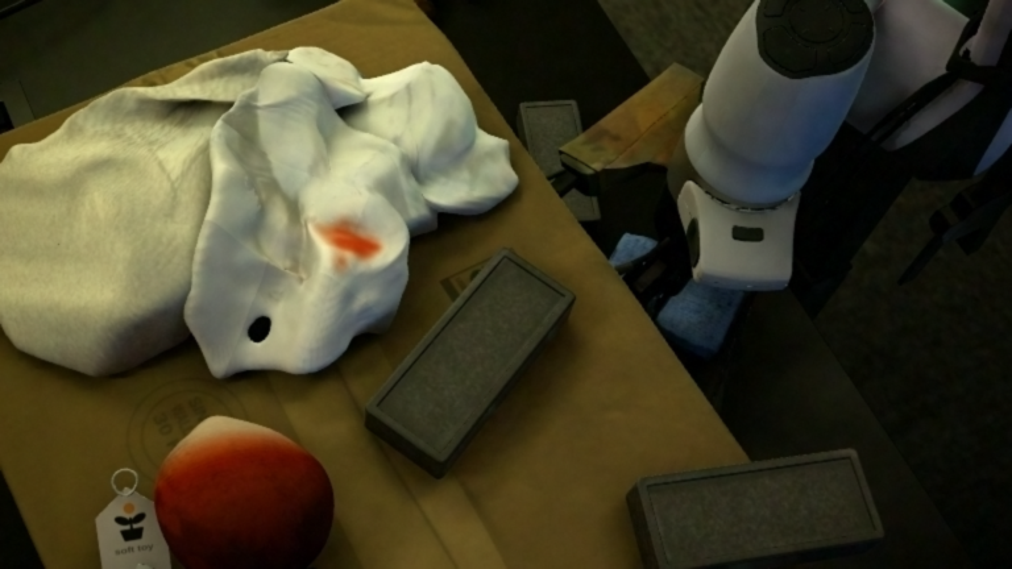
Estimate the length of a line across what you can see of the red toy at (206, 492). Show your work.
Physical span ≈ 10.4 cm
Edges: (117, 492), (333, 492)
Span in the image = 333 - 117 = 216 px
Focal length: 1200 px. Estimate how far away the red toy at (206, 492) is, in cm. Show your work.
Depth = focal length · physical span / span in the image = 1200 · 10.4 / 216 = 57.8 cm
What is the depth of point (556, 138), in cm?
105.4
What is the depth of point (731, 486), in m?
0.637
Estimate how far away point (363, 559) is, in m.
0.621
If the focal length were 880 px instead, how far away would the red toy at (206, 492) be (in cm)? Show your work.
Depth = focal length · physical span / span in the image = 880 · 10.4 / 216 = 42.4 cm
